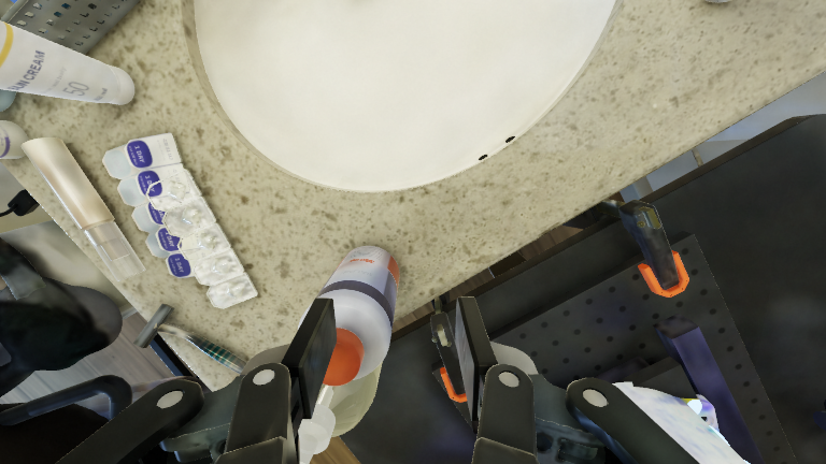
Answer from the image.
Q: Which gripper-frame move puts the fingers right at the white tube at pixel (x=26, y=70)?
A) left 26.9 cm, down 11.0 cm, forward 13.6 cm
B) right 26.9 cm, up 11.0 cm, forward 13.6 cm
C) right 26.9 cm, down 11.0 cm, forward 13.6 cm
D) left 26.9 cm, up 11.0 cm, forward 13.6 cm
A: D
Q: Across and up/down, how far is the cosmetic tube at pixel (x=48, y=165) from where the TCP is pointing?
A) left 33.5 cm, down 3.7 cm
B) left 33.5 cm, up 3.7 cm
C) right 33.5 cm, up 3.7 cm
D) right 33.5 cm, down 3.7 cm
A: B
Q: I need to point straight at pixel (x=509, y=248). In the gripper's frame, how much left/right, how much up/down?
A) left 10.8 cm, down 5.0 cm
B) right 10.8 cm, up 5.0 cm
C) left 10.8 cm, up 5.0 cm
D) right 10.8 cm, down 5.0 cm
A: D
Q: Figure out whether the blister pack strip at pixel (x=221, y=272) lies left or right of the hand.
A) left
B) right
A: A
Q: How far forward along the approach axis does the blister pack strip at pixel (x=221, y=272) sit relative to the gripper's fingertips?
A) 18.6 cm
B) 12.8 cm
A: A
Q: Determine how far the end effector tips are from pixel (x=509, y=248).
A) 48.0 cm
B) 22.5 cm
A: B
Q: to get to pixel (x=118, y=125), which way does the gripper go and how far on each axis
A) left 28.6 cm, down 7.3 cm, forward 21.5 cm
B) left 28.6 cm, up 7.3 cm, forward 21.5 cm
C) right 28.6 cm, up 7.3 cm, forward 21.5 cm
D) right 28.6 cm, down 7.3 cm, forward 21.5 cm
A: B
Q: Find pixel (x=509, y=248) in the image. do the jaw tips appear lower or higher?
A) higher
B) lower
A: B
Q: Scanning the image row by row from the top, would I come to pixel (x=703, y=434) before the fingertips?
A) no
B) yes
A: A
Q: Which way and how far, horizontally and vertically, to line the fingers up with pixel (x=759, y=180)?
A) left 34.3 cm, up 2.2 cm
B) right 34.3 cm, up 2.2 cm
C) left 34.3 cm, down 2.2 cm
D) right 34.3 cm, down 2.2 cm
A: B
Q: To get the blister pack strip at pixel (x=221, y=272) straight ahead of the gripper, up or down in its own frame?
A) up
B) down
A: B
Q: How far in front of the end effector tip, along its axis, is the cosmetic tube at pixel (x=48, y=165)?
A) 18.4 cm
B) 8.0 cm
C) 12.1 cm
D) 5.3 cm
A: A
